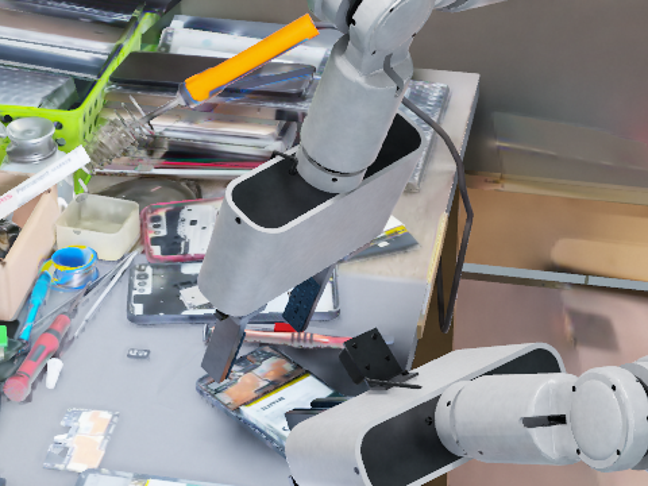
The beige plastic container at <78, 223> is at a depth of 1.64 metres.
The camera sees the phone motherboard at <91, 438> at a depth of 1.42 metres.
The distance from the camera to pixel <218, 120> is 1.69 metres.
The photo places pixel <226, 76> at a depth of 1.62 metres.
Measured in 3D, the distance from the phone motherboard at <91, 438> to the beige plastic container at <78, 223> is 0.27 metres.
